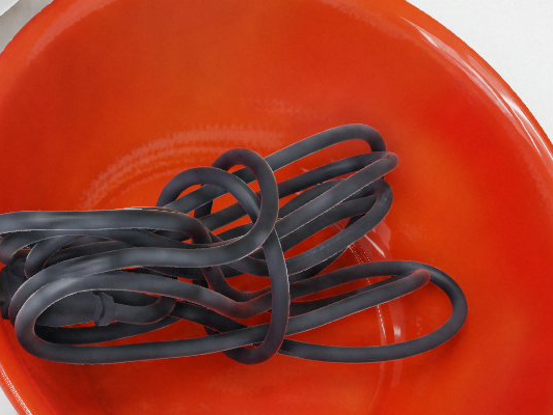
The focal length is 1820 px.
What's the distance to the black cable at (67, 255) from the camera position? Round it. 39 cm
What's the distance to point (516, 113) from the camera position? Round it. 46 cm
What's the distance to point (225, 294) from the camera position? Round it. 42 cm
What's the distance to point (422, 62) from the camera position? Round it. 47 cm
What's the distance to point (390, 145) from the camera position? Round it. 48 cm
